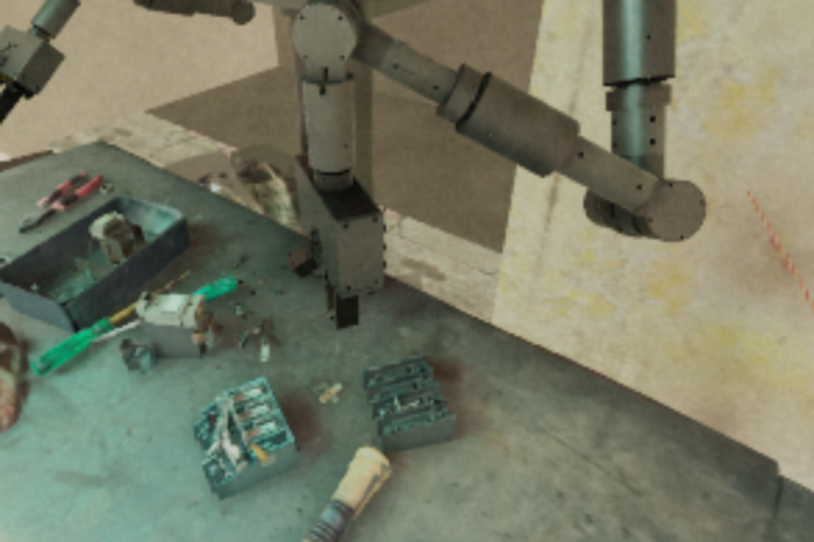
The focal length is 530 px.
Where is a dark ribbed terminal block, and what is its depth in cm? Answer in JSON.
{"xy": [409, 429], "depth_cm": 49.5}
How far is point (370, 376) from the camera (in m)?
0.564
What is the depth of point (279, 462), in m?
0.486
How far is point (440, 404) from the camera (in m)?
0.515
